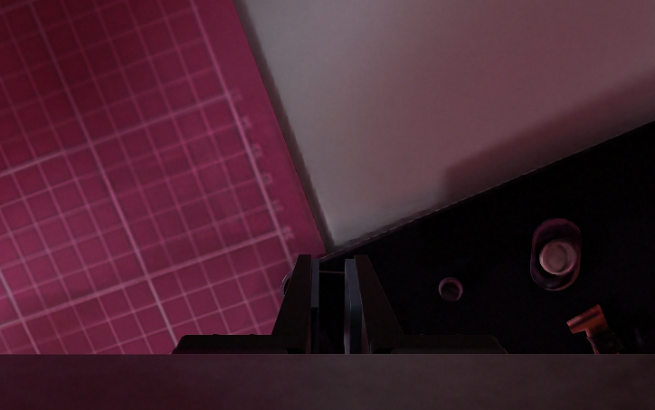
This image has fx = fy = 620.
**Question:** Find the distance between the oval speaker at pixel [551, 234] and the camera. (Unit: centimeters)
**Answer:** Roughly 21.1 centimeters.

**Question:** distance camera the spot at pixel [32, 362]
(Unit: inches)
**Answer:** Roughly 4.5 inches.

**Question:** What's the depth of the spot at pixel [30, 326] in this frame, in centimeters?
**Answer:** Roughly 22.7 centimeters.

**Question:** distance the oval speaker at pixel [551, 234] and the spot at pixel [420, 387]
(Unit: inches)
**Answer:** Roughly 4.8 inches.

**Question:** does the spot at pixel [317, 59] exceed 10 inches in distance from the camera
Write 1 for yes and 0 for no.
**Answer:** 0

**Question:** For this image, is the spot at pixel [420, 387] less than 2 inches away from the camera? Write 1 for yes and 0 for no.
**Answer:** 0

